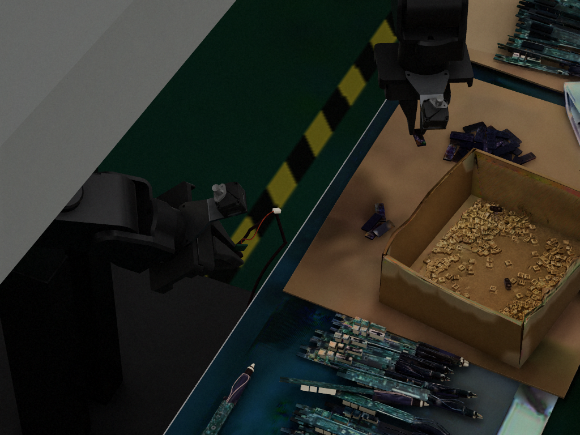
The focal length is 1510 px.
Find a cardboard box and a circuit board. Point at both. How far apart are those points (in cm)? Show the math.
Cardboard box: at (456, 271), depth ~ 163.8 cm
Circuit board: at (402, 401), depth ~ 150.8 cm
Offset in the image plane ~ 14.3 cm
Depth offset = 163.8 - 150.8 = 13.0 cm
Distance = sqrt(offset in the image plane**2 + depth offset**2) = sqrt(14.3**2 + 13.0**2) = 19.3 cm
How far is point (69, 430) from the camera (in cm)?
201.9
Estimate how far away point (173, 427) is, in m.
1.493
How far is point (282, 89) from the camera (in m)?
2.981
